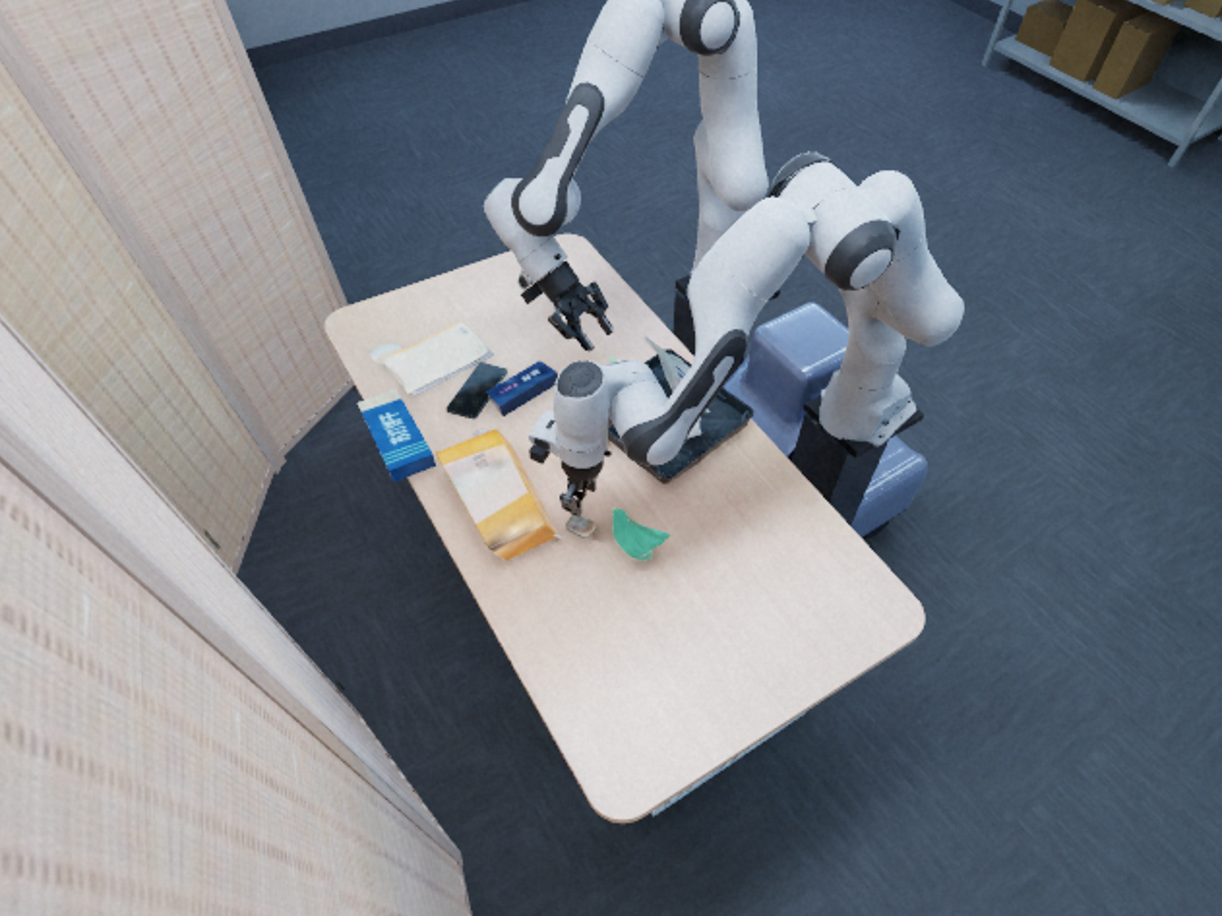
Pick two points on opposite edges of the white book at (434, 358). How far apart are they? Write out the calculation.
True size ≈ 21.5 cm
Edge pixels: (395, 379), (478, 337)
Size in pixels = √((478 - 395)² + (379 - 337)²) = 93 px
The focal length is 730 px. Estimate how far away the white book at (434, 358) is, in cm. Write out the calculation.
Distance from the camera = focal length · true size / size in pixels = 730 · 21.5 / 93 = 168.8 cm
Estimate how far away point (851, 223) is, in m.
0.99
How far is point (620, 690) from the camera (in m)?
1.25
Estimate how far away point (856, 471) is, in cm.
166.3
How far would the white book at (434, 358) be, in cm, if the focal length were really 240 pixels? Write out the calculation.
Distance from the camera = focal length · true size / size in pixels = 240 · 21.5 / 93 = 55.5 cm
